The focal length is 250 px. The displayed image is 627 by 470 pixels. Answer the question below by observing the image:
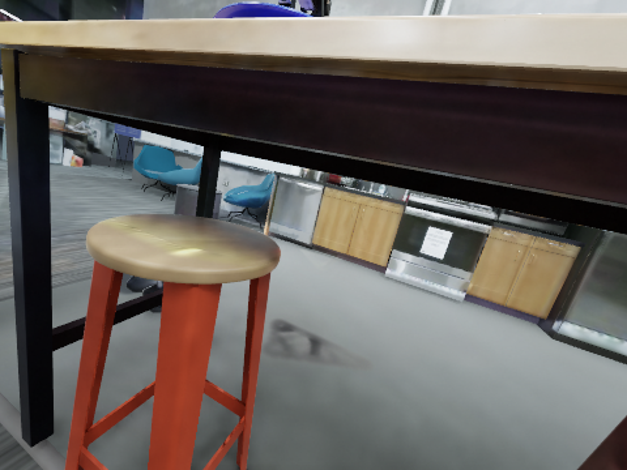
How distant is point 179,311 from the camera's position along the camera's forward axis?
352 millimetres

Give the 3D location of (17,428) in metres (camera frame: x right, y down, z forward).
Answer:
(-0.833, 0.545, 0.662)

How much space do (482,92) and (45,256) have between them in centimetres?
85.5

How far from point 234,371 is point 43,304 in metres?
0.703

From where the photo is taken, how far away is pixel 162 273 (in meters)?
0.319

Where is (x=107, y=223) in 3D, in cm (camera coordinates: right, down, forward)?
(-35.8, -2.0, 41.4)

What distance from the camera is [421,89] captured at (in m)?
0.228

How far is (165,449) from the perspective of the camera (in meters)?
0.384

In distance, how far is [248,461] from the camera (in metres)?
0.741

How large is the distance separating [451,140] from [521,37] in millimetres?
77

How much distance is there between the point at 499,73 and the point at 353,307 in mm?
1824

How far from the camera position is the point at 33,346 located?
57.6 cm

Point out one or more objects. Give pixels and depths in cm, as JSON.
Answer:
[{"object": "stool", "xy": [192, 242], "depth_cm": 42.6}]

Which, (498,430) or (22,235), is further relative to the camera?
(498,430)

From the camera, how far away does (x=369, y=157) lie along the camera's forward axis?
0.251 meters

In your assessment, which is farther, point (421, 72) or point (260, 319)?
point (260, 319)

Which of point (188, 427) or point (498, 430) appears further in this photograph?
point (498, 430)

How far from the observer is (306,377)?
1110 millimetres
